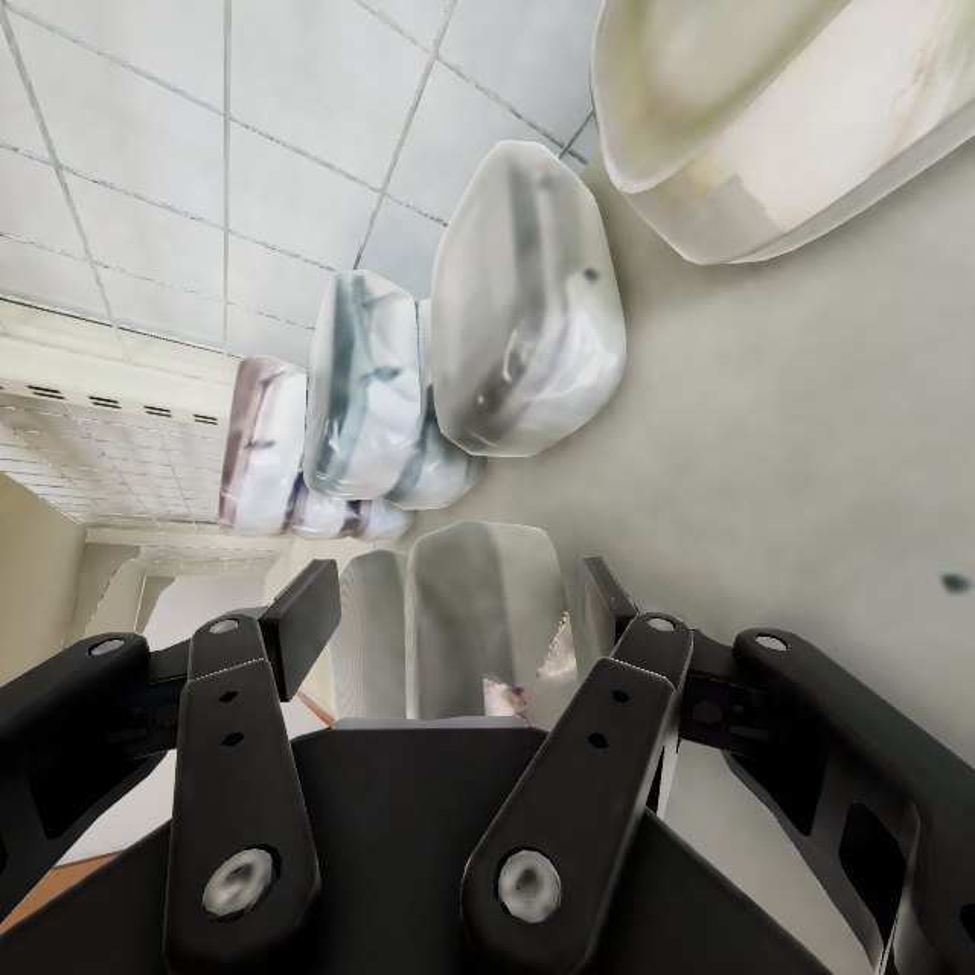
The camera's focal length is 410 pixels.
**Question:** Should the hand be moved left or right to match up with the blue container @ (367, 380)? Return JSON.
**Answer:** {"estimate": "left"}

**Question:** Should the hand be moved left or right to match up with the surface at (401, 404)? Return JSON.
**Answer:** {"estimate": "left"}

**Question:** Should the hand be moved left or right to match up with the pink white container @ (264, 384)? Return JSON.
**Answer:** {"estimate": "left"}

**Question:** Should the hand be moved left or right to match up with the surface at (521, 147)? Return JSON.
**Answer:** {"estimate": "right"}

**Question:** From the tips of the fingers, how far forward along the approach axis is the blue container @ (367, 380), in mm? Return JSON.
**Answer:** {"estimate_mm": 79}

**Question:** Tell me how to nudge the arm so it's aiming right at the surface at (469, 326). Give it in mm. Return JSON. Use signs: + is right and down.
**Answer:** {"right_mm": 2, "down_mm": -87}

